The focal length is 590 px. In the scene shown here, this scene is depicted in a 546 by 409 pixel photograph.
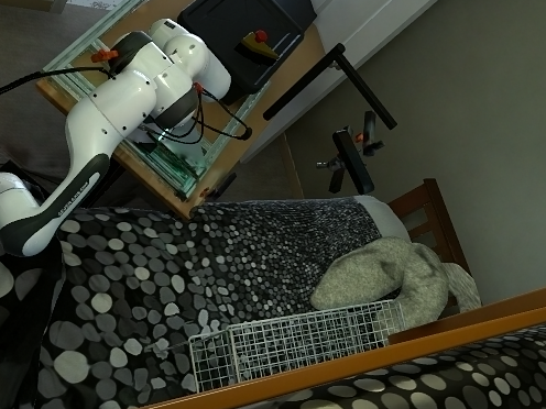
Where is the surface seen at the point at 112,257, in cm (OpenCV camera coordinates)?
(-44.6, 14.7, 160.2)

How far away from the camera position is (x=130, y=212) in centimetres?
174.9

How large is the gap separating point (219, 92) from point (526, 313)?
0.998m

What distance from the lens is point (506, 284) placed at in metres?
2.251

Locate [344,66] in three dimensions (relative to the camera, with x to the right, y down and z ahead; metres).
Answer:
(0.219, -0.436, 1.903)

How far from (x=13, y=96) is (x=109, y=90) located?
159.9 cm

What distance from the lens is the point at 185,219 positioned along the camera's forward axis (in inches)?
71.98

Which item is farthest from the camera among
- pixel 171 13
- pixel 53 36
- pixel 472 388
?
pixel 53 36

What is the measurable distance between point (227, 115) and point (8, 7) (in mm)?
1317

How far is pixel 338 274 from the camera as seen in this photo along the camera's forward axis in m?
1.994

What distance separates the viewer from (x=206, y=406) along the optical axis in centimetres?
46.8

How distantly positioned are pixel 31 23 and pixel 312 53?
1.300 m

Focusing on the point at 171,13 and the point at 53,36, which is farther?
the point at 53,36

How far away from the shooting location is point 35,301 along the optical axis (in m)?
1.360

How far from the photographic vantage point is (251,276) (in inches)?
71.38

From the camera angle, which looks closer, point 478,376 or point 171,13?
point 478,376

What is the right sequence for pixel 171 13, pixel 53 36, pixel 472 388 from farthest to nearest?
1. pixel 53 36
2. pixel 171 13
3. pixel 472 388

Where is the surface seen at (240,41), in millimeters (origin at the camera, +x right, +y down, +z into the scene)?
(-113, -547, 1991)

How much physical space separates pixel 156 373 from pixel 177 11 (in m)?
1.303

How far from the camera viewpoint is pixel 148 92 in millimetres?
1135

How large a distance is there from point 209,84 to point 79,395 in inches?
32.92

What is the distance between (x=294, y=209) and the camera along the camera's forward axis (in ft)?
6.919
